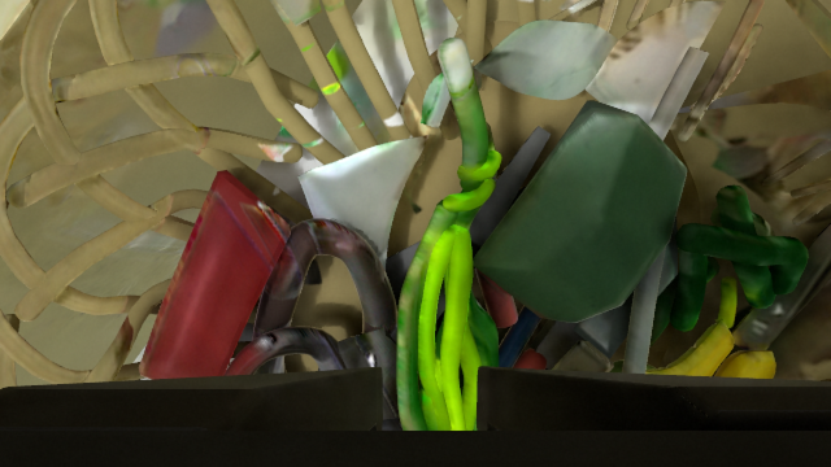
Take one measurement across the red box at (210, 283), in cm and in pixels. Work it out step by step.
Real size ~ 2.7 cm
Opposite edges: (175, 269), (255, 303)
Size in pixels = sqrt((255 - 175)**2 + (303 - 269)**2) = 87 px
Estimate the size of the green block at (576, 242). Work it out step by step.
Real size ~ 6.6 cm
Opposite edges: (529, 308), (655, 133)
Size in pixels = sqrt((655 - 529)**2 + (308 - 133)**2) = 216 px
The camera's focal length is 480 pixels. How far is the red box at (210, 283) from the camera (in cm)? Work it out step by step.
Distance = focal length * real size / size in pixels = 480 * 2.7 / 87 = 14.9 cm
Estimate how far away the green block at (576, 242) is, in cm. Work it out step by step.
Distance = focal length * real size / size in pixels = 480 * 6.6 / 216 = 14.7 cm
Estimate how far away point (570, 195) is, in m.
0.142
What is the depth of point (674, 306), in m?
0.168
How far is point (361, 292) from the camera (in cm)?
16.3
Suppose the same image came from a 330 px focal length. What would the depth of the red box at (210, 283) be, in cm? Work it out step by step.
Distance = focal length * real size / size in pixels = 330 * 2.7 / 87 = 10.2 cm
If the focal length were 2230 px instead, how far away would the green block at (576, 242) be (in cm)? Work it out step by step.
Distance = focal length * real size / size in pixels = 2230 * 6.6 / 216 = 68.1 cm
